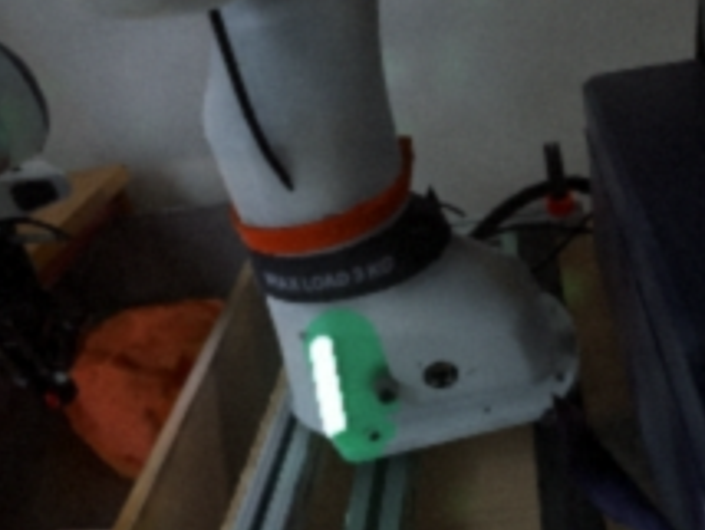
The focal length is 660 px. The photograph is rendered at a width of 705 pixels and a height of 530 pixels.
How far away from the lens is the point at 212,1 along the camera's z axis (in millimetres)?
313

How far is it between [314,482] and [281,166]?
0.793ft

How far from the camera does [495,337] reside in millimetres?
420

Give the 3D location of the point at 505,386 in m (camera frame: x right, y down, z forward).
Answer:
(0.109, 0.086, 0.440)

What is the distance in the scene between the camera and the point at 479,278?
1.429ft

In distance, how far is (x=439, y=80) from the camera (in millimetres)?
1031

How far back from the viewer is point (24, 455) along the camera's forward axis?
3.040 feet

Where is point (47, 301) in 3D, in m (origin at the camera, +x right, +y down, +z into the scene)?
(-0.249, 0.035, 0.621)

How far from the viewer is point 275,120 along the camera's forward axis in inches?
14.69

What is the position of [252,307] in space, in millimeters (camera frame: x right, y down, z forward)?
(-104, 53, 791)

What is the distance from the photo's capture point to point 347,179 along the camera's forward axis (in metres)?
0.39

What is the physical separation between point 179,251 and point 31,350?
1.745ft

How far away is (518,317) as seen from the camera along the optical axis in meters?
0.43

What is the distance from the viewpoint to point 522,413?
0.42 meters
